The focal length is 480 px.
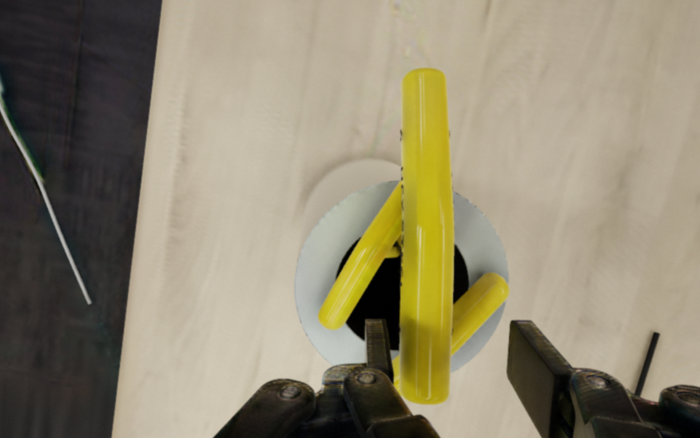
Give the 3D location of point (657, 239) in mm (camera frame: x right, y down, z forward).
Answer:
(249, 16, 391)

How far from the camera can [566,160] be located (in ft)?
1.23

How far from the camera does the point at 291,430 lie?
104 mm

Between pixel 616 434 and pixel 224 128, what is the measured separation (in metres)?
0.32

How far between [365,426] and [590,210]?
34.3 centimetres

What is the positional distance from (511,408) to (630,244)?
6.62 inches

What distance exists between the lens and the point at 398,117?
359 mm

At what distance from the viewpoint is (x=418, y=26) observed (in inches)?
13.67

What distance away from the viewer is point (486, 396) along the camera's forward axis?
0.41 m

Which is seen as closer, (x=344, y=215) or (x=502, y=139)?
(x=344, y=215)

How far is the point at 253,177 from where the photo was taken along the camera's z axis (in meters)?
0.36

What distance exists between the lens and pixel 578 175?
376 mm

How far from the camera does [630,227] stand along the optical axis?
387 millimetres

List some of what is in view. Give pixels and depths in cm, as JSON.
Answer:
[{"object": "short yellow wrench", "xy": [472, 317], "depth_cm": 20.5}, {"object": "large yellow wrench", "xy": [436, 213], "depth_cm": 16.7}]

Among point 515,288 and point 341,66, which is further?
point 515,288

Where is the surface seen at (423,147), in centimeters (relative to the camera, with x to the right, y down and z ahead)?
(2.7, -2.6, 17.3)

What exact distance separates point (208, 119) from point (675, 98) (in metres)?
0.36

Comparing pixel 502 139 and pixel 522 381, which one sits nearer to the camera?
pixel 522 381
